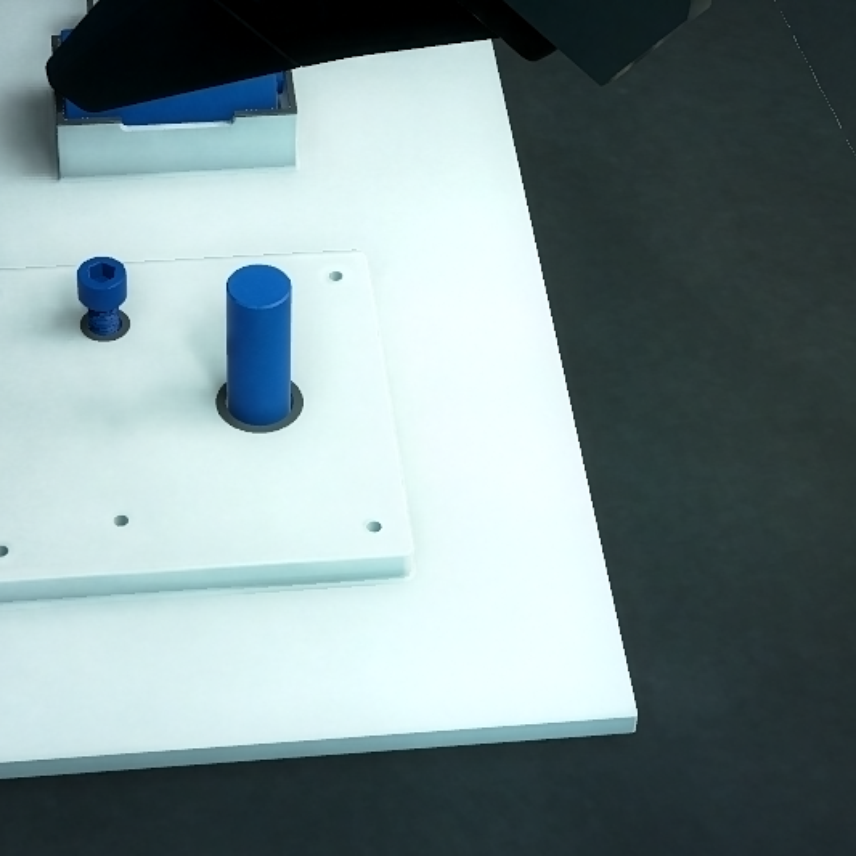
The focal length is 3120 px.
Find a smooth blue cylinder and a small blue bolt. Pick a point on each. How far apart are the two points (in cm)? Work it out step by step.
Smooth blue cylinder: pixel (262, 291), depth ≈ 76.3 cm
Small blue bolt: pixel (103, 294), depth ≈ 79.5 cm
Offset across the image ≈ 4.2 cm
Depth offset = 79.5 - 76.3 = 3.2 cm
Distance = √(offset across the image² + depth offset²) = √(4.2² + 3.2²) = 5.3 cm
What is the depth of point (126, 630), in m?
0.751
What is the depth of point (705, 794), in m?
0.732
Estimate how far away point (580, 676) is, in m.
0.747
